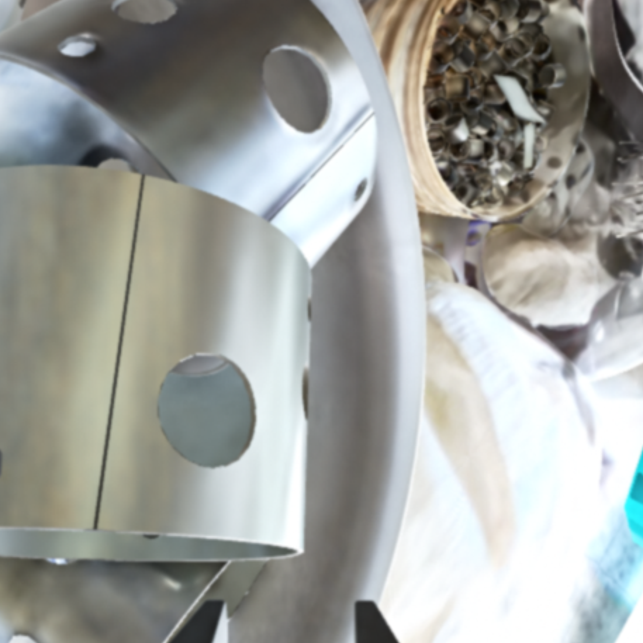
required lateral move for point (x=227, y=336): Left.
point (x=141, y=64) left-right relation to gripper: Left.
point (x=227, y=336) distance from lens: 14.7 centimetres.
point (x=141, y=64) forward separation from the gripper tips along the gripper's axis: 5.0 centimetres.
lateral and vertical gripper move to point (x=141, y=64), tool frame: Left by 3.4 centimetres, up by 11.0 centimetres.
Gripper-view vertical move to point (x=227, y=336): Up.
